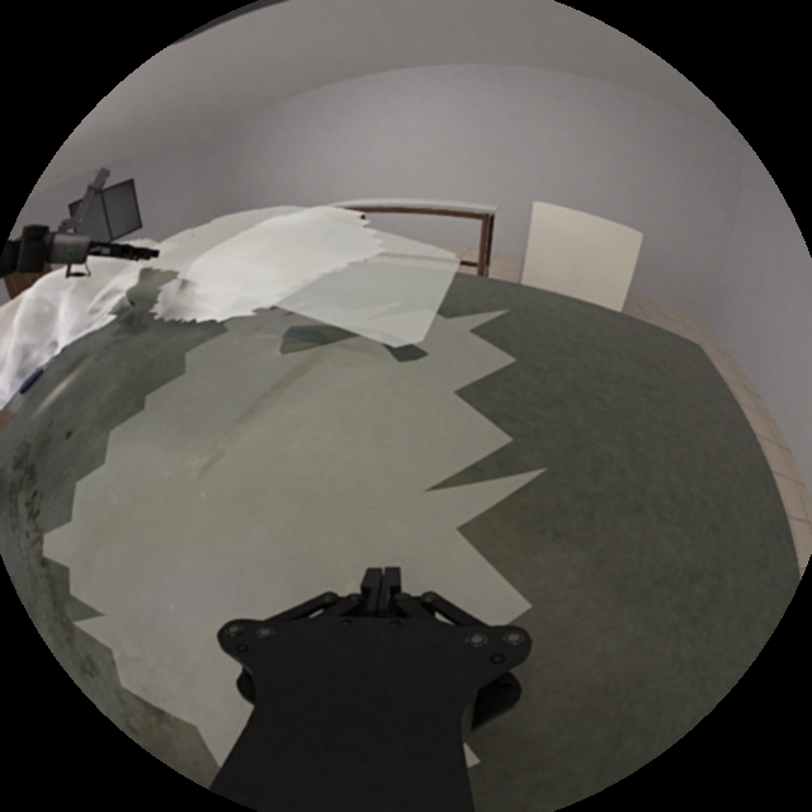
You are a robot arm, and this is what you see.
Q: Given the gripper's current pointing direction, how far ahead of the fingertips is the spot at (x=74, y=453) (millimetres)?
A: 40
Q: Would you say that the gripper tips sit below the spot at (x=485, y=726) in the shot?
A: no
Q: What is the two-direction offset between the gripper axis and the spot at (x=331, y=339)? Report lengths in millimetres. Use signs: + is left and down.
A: +68, -169
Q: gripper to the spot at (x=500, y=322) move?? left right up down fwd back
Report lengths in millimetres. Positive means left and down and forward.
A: -122, -200, +185
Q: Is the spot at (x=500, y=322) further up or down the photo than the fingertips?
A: up
